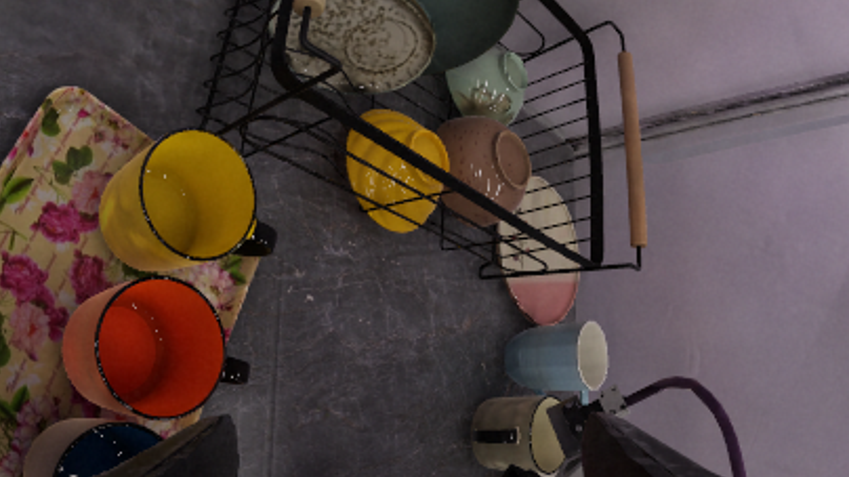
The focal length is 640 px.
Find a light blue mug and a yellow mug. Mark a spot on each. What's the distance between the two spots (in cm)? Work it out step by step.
Light blue mug: at (551, 345), depth ≈ 72.3 cm
Yellow mug: at (206, 219), depth ≈ 46.2 cm
Offset in the image plane ≈ 33.6 cm
Depth offset = 72.3 - 46.2 = 26.1 cm
Total distance = sqrt(offset in the image plane^2 + depth offset^2) = sqrt(33.6^2 + 26.1^2) = 42.5 cm
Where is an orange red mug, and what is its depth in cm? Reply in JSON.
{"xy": [154, 375], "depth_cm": 43.3}
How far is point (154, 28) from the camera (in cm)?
46.8
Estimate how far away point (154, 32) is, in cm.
46.8
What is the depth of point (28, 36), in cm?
38.5
